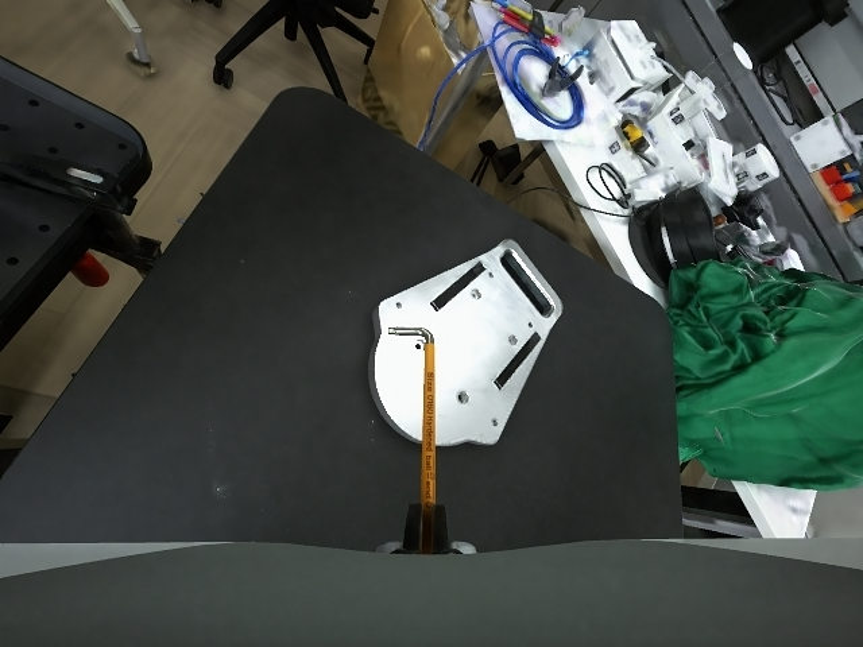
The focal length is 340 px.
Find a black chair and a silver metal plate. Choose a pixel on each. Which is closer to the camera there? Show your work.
Black chair: at (314, 15), depth: about 105.7 cm
Silver metal plate: at (472, 344), depth: about 37.9 cm
Compare the depths: 37.9 < 105.7
Closer to the camera: silver metal plate
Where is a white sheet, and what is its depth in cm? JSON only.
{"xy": [540, 131], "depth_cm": 63.9}
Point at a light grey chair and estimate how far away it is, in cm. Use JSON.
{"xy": [123, 12], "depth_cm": 93.1}
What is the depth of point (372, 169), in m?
0.411
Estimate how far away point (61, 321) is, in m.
0.819
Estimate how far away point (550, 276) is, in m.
0.500
